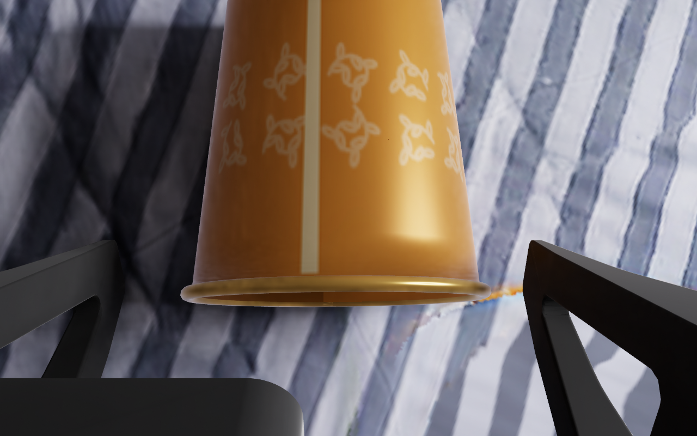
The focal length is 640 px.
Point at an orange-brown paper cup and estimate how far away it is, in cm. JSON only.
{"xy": [331, 191], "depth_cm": 12.3}
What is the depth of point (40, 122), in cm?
17.8
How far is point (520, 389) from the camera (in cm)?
19.3
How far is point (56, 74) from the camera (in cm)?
18.0
